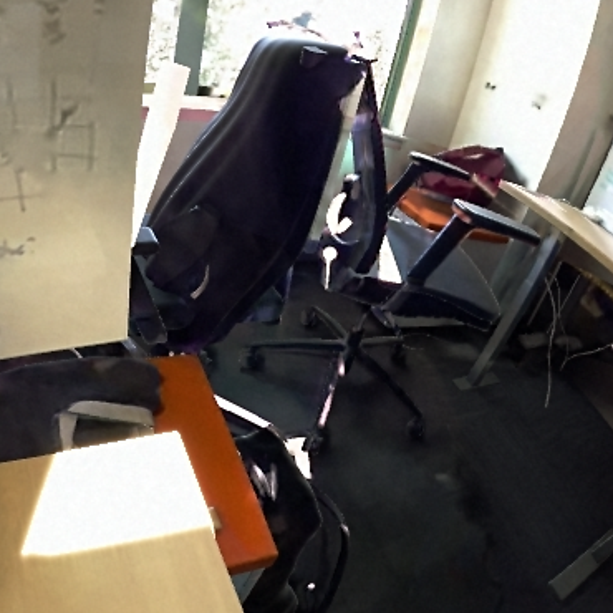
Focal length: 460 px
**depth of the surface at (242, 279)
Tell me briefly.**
Roughly 33.8 inches from the viewpoint.

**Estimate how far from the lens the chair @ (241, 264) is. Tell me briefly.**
33.9 inches or so.

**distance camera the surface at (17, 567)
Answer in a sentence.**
It's about 7.8 inches away.

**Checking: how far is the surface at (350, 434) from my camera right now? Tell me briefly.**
Looks like 59.4 inches.

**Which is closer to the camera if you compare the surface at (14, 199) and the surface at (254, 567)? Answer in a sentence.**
The surface at (14, 199) is closer.

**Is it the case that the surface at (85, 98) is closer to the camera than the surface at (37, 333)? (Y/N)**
Y

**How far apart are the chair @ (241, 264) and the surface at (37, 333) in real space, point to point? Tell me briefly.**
~20.6 inches

